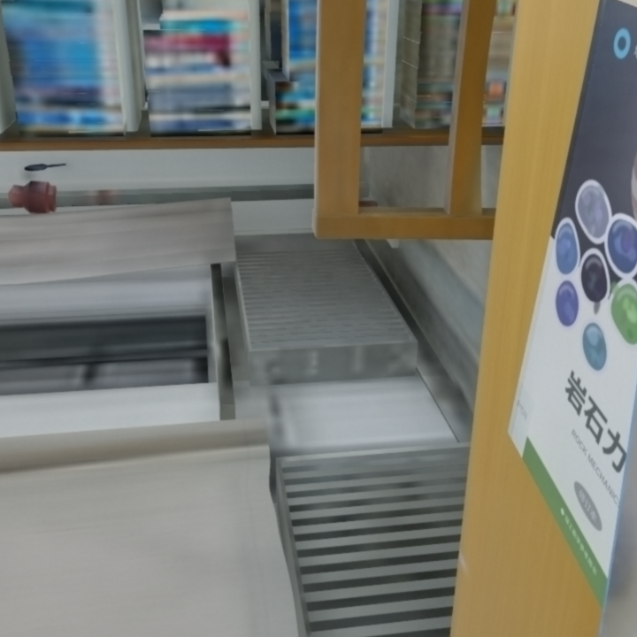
Input: Depth reading at the spot at pixel <594, 267>?
Output: 37.1 centimeters
Input: camera to the spot at pixel <607, 66> distance pls
Output: 35.0 centimeters
Input: how much farther is the spot at pixel <517, 264> compared to the spot at pixel <618, 169>
Output: 21.2 centimeters
Input: In this image, is the spot at pixel <575, 629> over 30 centimeters away from the camera? Reply YES or NO.
Output: YES
